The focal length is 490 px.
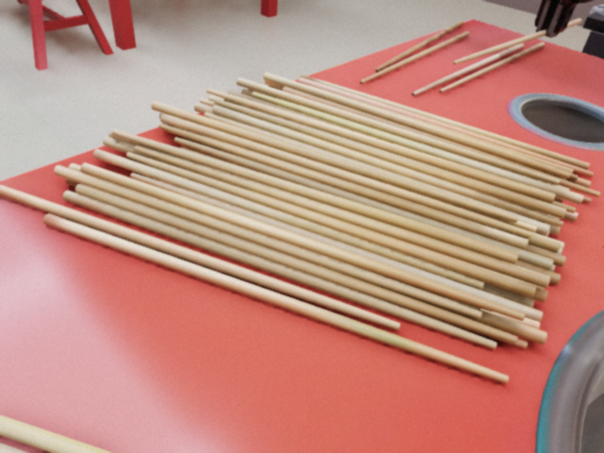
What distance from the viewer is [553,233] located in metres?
0.36

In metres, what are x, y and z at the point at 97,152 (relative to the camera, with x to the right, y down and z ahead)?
(-0.157, -0.057, 0.377)

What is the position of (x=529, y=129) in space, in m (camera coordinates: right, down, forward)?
(0.226, -0.096, 0.487)

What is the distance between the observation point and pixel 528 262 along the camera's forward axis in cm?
32.1

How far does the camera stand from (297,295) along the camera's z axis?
0.29m

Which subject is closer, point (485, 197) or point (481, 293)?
point (481, 293)

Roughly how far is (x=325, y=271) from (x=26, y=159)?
1685 millimetres

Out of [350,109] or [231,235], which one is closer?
[231,235]

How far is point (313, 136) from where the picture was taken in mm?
406

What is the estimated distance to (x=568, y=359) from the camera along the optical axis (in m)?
0.27

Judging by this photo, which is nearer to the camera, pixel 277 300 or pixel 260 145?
pixel 277 300

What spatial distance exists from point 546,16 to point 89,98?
1902 millimetres

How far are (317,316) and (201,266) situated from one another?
0.08 m

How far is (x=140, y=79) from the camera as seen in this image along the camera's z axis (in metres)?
2.22

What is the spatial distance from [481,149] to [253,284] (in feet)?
0.81

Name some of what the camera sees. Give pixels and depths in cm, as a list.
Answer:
- wooden chopstick (494, 49): 52.2 cm

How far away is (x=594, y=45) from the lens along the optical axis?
0.79m

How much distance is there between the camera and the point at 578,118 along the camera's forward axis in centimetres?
53.2
